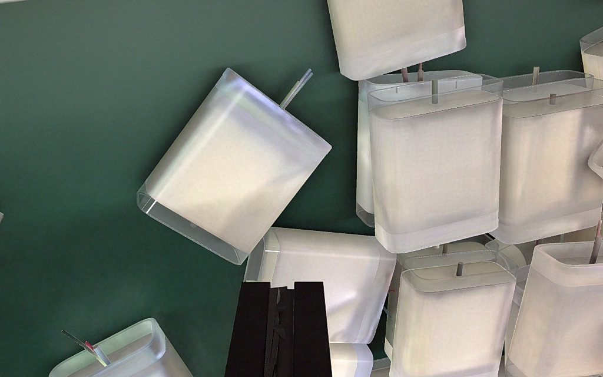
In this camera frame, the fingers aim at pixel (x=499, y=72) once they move up.
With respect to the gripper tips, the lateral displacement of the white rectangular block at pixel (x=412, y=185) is 3.9 cm to the right.
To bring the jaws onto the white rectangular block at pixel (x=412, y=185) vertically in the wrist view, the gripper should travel 0.8 cm up.
